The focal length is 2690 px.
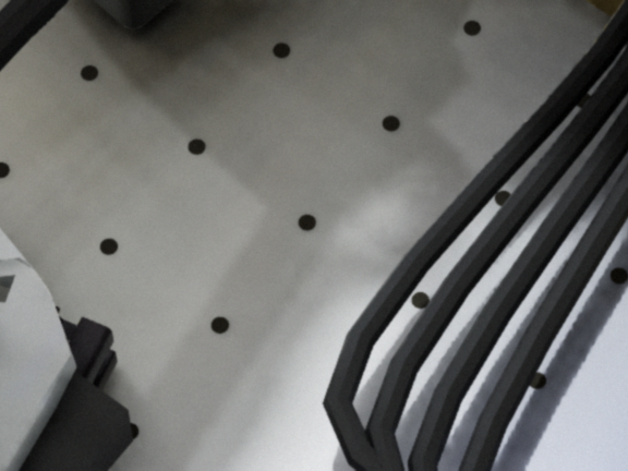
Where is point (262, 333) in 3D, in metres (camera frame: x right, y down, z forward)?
(-0.015, 0.027, 0.757)

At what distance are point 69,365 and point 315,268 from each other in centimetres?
9.2

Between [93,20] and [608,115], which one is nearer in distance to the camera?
[608,115]

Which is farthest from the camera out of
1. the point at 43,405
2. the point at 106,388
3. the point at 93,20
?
the point at 93,20

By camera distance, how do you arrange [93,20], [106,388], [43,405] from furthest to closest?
[93,20] > [106,388] > [43,405]

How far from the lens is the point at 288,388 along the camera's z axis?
750 millimetres

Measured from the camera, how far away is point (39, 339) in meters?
0.706

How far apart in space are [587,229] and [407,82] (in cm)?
8.6

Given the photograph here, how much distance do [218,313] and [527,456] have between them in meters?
0.096

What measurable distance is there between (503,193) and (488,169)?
3.6 centimetres

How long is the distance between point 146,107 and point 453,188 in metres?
0.093

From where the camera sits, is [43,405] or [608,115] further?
[608,115]

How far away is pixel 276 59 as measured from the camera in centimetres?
79.5

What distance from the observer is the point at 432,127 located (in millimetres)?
786

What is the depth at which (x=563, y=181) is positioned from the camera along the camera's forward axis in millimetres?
778

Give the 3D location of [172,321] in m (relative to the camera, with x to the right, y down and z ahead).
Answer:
(-0.040, 0.024, 0.759)

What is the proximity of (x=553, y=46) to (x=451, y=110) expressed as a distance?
0.123 feet

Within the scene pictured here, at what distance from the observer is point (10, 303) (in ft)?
2.333

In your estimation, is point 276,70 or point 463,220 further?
point 276,70

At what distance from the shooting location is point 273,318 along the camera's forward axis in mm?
759

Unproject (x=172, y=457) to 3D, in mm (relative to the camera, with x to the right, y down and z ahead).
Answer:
(-39, 61, 741)

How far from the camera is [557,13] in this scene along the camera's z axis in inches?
31.57

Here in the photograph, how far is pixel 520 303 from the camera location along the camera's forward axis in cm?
72.6
